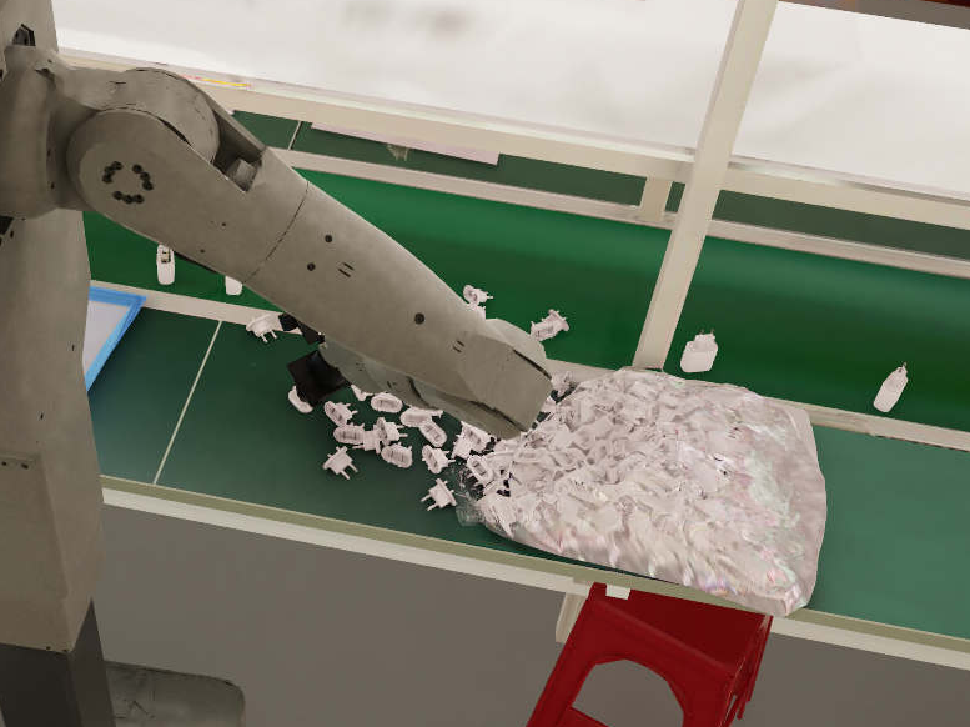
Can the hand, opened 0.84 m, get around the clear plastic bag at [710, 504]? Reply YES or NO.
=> YES.
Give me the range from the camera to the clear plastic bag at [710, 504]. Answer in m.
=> 1.7 m.
